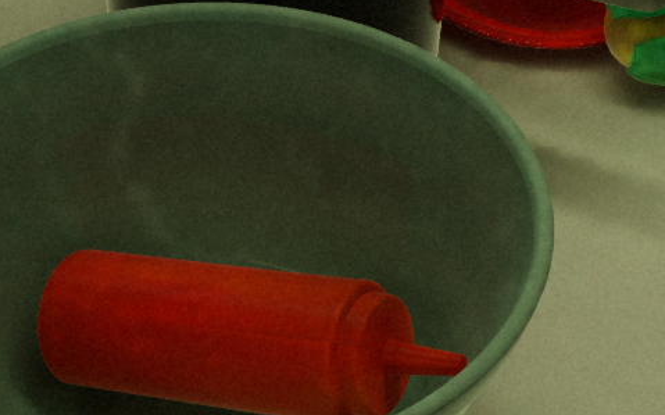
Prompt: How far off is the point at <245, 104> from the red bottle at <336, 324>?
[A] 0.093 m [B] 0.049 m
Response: [A] 0.093 m

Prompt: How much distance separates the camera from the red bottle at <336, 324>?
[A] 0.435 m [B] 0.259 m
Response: [A] 0.435 m

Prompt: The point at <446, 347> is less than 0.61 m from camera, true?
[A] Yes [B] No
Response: [A] Yes

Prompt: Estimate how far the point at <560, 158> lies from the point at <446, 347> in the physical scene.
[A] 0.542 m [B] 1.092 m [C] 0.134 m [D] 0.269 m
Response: [C] 0.134 m

